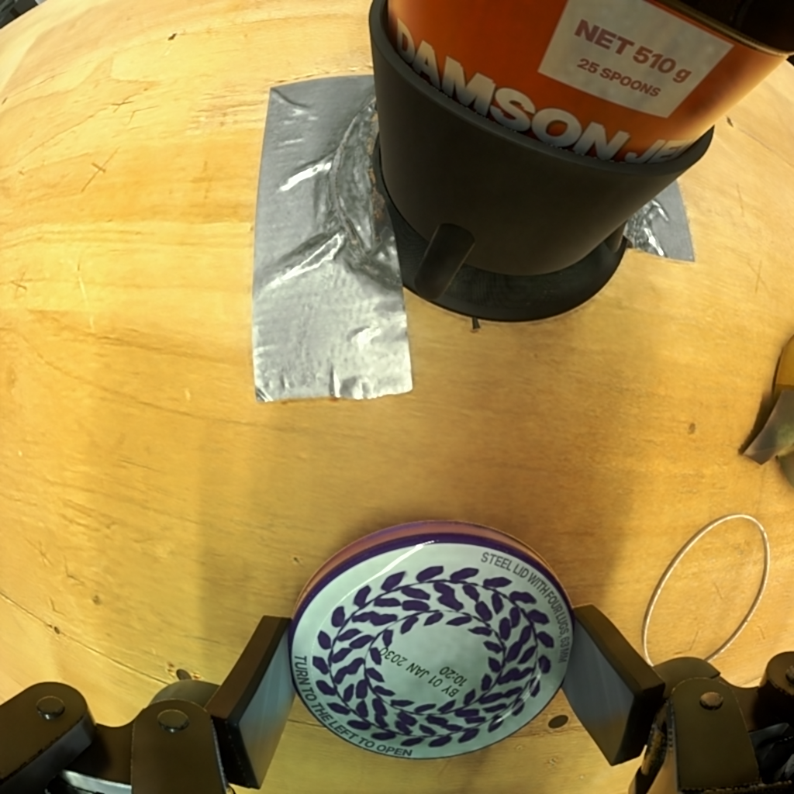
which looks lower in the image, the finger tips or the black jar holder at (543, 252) The finger tips.
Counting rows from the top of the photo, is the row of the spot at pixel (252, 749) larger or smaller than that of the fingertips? Larger.
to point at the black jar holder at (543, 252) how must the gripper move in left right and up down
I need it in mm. 29 mm to the right, 96 mm up.
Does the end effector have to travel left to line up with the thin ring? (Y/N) N.
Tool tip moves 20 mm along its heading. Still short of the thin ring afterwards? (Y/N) Y.
